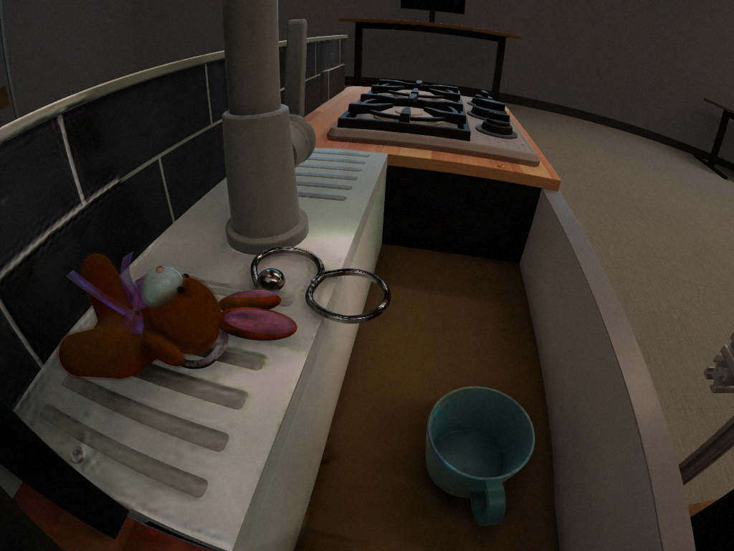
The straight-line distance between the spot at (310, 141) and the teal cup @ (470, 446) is 0.21 metres.
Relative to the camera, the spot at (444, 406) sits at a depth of 0.20 metres.
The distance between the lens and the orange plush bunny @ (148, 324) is 0.12 metres.
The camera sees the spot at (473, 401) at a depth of 0.21 metres.
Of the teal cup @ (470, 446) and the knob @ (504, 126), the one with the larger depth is the knob.
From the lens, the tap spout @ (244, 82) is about 0.15 metres away.
